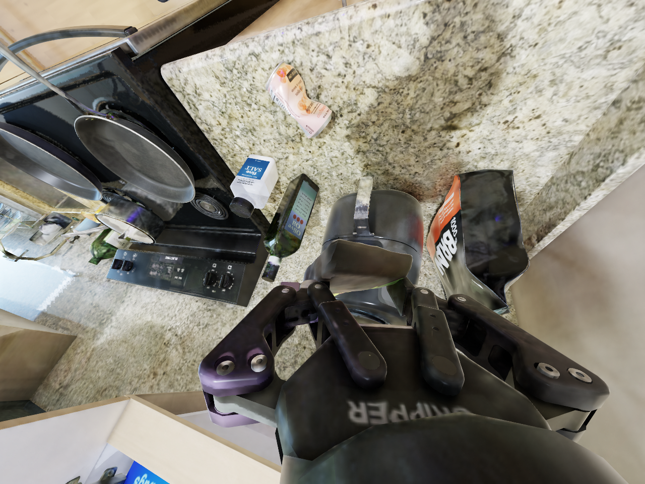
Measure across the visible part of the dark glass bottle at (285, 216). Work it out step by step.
Actual size ≈ 9.2 cm
Edges: (275, 212), (306, 226)
Size in the image = √((306 − 275)² + (226 − 212)²) = 34 px
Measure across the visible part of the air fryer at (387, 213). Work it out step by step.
Actual size ≈ 23.3 cm
Edges: (330, 210), (419, 215)
Size in the image = √((419 − 330)² + (215 − 210)²) = 89 px
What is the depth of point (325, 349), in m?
0.081
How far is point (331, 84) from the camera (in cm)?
38.4
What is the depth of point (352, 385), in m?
0.067
